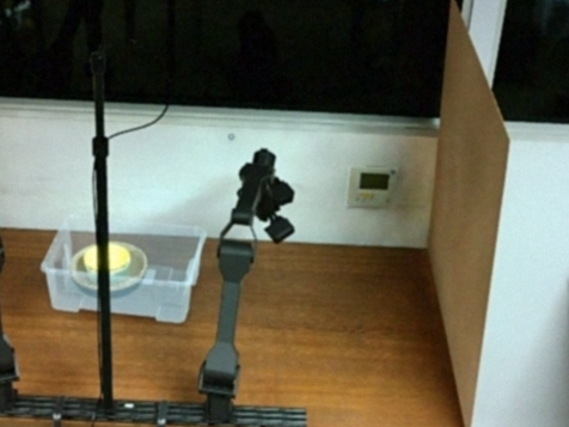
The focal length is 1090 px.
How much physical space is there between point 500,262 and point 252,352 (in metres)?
0.883

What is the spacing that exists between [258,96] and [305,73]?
14.2cm

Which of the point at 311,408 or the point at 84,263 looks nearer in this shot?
the point at 311,408

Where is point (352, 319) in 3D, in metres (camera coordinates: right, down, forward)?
(0.176, 0.277, 2.842)

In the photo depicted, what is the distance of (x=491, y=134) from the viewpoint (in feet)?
7.378

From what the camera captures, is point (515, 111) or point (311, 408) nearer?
point (311, 408)

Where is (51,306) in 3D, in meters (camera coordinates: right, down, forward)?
(-0.604, 0.242, 2.812)

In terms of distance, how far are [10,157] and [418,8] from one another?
1182mm

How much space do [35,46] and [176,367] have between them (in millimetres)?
948

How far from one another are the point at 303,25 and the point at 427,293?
31.17 inches

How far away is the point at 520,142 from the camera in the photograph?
9.806ft

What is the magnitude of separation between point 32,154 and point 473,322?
132.0cm

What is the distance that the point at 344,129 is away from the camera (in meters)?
2.963

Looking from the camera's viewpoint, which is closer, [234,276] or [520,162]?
[234,276]

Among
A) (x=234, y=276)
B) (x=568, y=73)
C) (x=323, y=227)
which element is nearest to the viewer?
(x=234, y=276)

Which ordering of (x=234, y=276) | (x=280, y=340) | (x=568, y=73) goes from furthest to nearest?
(x=568, y=73)
(x=280, y=340)
(x=234, y=276)

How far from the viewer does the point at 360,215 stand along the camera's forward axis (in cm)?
310.4

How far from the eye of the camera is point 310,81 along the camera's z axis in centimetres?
294.5

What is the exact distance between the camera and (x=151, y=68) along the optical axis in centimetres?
292.3

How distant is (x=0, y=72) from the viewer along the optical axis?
9.602 ft

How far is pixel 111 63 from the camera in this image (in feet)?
9.565

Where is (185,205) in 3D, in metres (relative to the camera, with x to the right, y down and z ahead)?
(-0.280, -0.024, 3.085)

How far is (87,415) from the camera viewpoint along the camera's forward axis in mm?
2442
